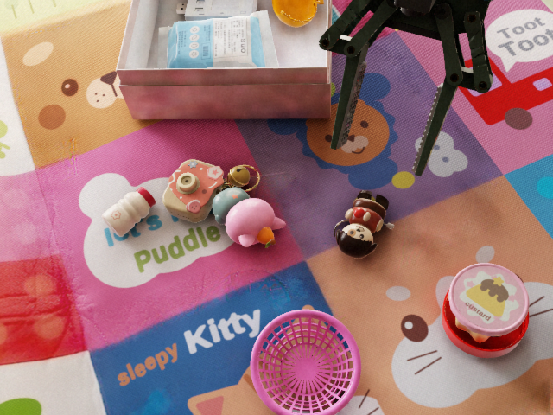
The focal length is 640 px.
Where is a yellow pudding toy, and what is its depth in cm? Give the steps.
Pixel: (479, 286)
Opposite edges: (452, 312), (525, 287)
Size in pixels = √((525 - 452)² + (312 - 287)²) = 77 px
Actual size ≈ 5.8 cm
Distance from the camera = focal length × actual size / size in pixels = 640 × 5.8 / 77 = 48.2 cm
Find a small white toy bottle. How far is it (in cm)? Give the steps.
Pixel: (125, 213)
Opposite edges: (109, 227), (144, 198)
Size in pixels = √((144 - 109)² + (227 - 198)²) = 45 px
Actual size ≈ 3.9 cm
Distance from the camera = focal length × actual size / size in pixels = 640 × 3.9 / 45 = 55.5 cm
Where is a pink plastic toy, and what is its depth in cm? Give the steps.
Pixel: (301, 367)
Opposite edges: (250, 362), (360, 362)
Size in pixels = 360 - 250 = 110 px
Actual size ≈ 8.2 cm
Distance from the camera = focal length × actual size / size in pixels = 640 × 8.2 / 110 = 47.7 cm
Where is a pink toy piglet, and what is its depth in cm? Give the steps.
Pixel: (248, 222)
Opposite edges: (234, 241), (256, 198)
Size in pixels = √((256 - 234)² + (241 - 198)²) = 48 px
Actual size ≈ 4.1 cm
Distance from the camera = focal length × actual size / size in pixels = 640 × 4.1 / 48 = 54.7 cm
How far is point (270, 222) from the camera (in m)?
0.542
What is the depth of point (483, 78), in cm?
43.9
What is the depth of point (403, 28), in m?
0.453
